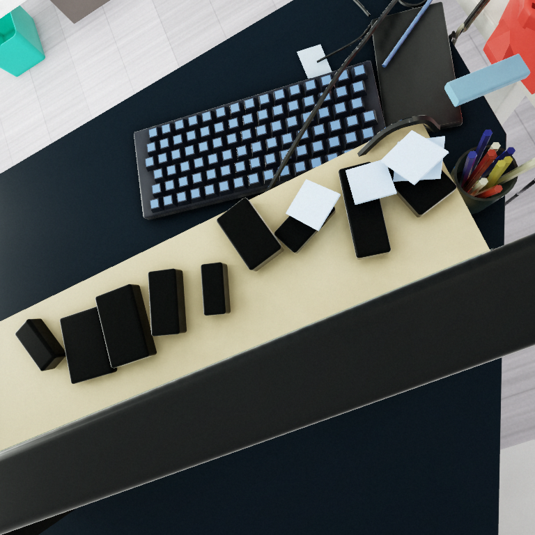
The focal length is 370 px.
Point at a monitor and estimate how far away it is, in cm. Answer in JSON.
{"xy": [75, 464], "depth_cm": 13.6}
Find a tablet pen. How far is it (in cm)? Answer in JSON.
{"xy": [399, 44], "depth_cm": 42.1}
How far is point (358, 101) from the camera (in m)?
0.42
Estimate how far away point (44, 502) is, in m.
0.14
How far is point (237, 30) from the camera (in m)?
1.31
